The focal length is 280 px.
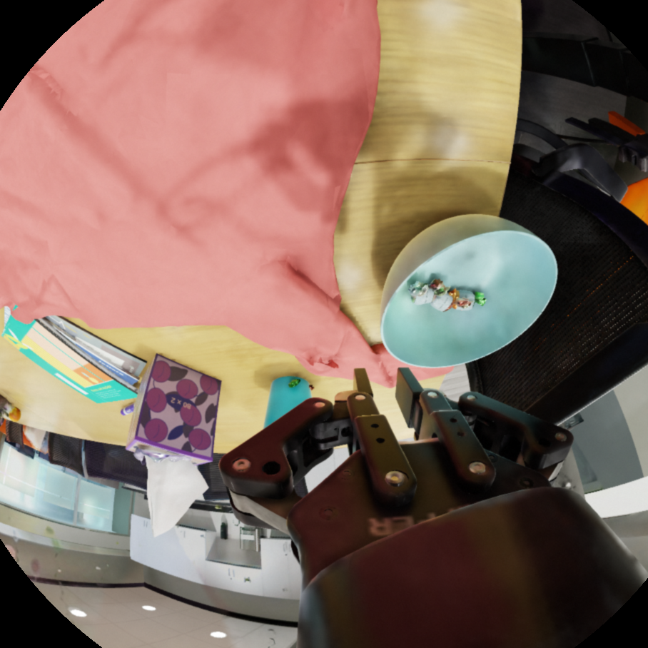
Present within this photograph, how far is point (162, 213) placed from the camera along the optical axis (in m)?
0.174

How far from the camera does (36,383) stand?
0.444m

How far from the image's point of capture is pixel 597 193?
20.8 cm

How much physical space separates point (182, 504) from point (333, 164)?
41.6 cm

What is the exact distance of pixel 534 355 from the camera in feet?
1.028

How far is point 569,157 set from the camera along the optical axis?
24.9cm

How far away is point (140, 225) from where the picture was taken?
17.9cm

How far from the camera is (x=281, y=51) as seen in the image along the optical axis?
0.101 metres

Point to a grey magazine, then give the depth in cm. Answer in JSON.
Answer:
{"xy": [132, 366], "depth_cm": 36.3}

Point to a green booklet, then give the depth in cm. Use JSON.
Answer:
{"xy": [37, 337], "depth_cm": 27.0}

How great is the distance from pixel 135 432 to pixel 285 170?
1.080ft

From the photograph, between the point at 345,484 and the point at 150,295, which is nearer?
the point at 345,484

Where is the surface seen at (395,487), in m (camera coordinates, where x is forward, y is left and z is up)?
(0.061, -0.018, -0.042)

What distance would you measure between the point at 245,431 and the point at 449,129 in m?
0.665

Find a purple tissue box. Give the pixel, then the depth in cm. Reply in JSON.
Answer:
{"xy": [163, 414], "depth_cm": 30.8}

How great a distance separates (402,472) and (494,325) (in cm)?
26.2

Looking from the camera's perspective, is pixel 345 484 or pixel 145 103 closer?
pixel 345 484

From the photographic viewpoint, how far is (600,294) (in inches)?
8.24

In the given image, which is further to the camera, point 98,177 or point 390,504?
point 98,177

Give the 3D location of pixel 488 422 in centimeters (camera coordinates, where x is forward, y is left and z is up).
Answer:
(10.8, -7.7, -4.6)
